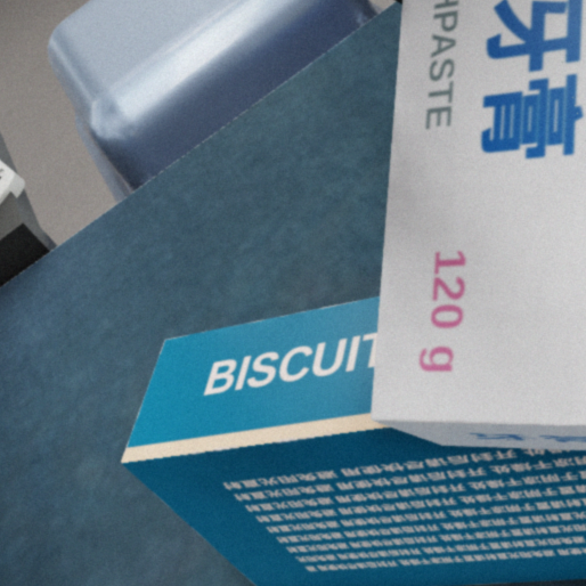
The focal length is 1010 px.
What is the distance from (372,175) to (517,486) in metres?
0.260

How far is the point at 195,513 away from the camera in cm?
32.4

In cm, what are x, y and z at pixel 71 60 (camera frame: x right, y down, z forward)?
(-15.6, -16.3, 72.8)

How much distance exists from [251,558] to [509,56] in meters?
0.206

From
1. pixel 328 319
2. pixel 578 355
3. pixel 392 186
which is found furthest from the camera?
pixel 328 319

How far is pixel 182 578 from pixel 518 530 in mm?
152

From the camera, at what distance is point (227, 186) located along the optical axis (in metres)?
0.568

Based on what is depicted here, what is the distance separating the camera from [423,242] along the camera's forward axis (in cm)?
19.6

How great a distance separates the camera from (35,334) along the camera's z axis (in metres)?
0.563

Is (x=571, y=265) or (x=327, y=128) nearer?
(x=571, y=265)

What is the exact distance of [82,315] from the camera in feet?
1.814

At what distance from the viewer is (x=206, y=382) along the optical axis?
31.4 centimetres

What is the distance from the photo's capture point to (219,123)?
668 millimetres

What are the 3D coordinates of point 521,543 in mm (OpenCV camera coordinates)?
(69, 75, 297)

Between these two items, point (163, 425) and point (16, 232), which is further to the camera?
point (16, 232)

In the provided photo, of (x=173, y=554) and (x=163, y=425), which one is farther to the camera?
(x=173, y=554)

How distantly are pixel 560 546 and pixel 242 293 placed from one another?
23.8 centimetres

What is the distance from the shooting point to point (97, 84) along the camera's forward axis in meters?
0.673

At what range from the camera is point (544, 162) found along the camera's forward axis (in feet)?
0.616

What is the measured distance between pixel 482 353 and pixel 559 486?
0.102 m

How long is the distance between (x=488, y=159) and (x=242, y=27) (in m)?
0.483

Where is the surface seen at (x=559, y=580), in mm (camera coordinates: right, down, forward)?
(84, 91, 311)

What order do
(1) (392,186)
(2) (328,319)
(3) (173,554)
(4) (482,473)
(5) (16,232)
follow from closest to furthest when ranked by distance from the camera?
(1) (392,186) → (4) (482,473) → (2) (328,319) → (3) (173,554) → (5) (16,232)
